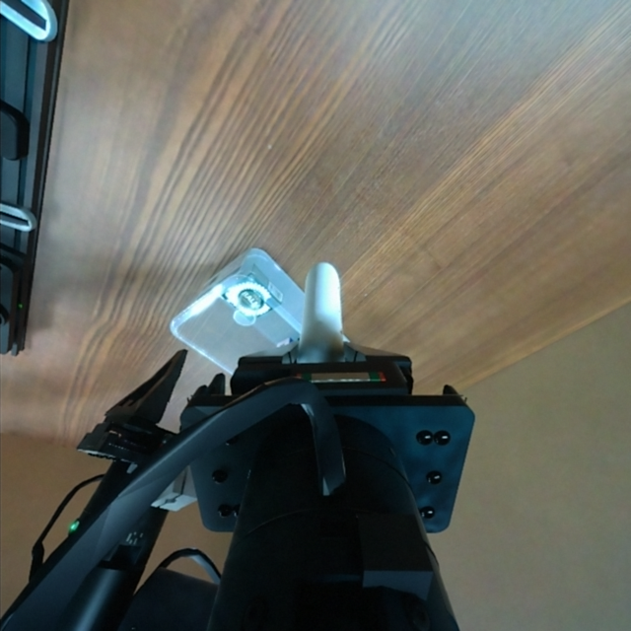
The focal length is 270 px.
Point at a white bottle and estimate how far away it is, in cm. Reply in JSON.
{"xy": [319, 321], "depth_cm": 16.8}
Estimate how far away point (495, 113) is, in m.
0.272
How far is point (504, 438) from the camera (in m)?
0.472
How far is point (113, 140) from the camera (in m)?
0.286
